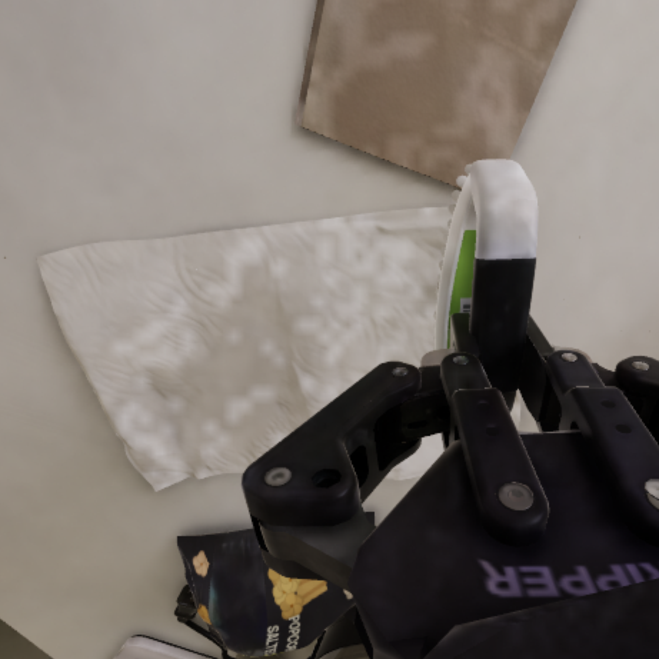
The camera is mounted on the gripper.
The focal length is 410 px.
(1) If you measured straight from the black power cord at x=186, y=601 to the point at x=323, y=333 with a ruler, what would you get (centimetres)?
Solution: I get 31.8 cm.
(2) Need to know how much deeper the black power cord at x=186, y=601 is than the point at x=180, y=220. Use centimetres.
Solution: The gap is 13.6 cm.
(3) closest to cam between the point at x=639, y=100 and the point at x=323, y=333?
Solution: The point at x=639, y=100, it seems.
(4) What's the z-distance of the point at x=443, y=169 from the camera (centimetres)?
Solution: It's about 22.0 cm away.
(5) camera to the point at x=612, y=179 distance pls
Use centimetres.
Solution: Its depth is about 20.7 cm.
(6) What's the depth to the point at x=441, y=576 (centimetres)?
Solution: The camera is 5.9 cm from the point at x=441, y=576.
